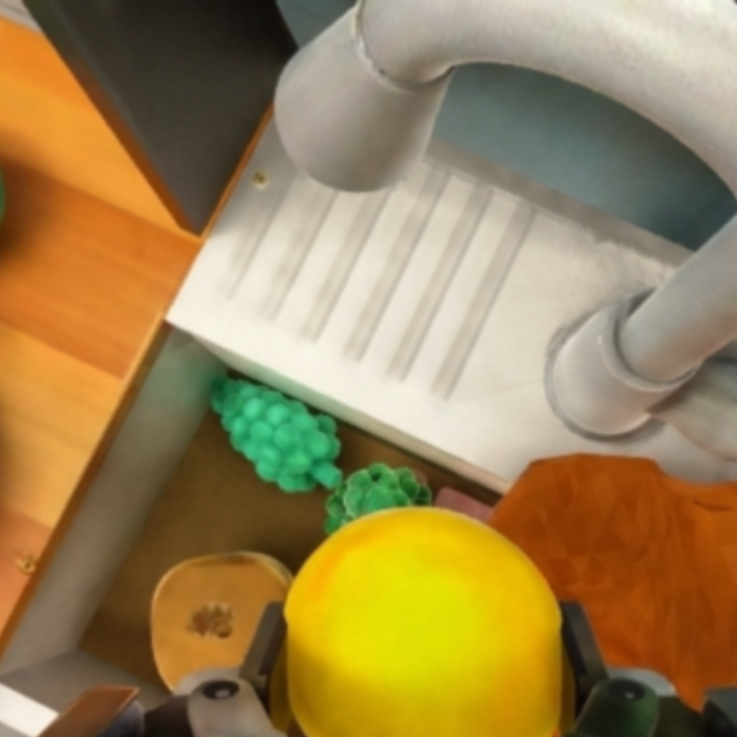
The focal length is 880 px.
To point right at the grapes located at (266, 430), I need to shift 72 mm to the left and 2 mm up.
The forward distance from the fingertips along the gripper's pointing direction to the grapes located at (266, 430) is 197 mm.
